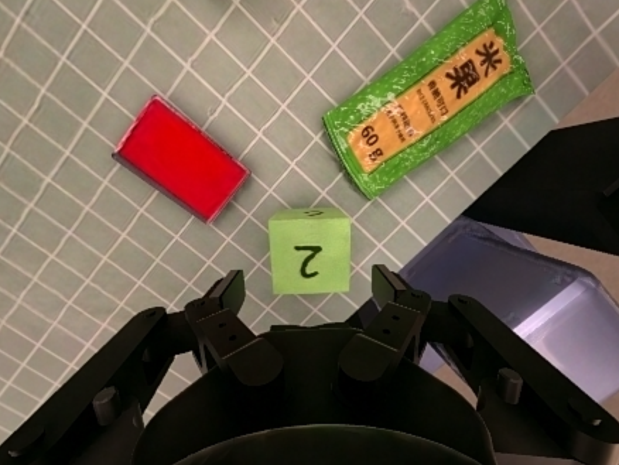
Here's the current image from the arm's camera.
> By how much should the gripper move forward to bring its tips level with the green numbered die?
Something like 1.7 inches.
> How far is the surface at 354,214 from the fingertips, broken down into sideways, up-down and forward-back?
Move the gripper 2.2 inches right, 1.0 inches up and 4.5 inches forward.
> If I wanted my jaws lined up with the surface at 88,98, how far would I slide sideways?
8.9 inches left or so.
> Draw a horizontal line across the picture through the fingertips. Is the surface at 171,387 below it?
Yes.
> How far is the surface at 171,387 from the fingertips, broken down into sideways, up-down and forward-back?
Estimate: 7.5 inches left, 8.7 inches down and 4.5 inches forward.
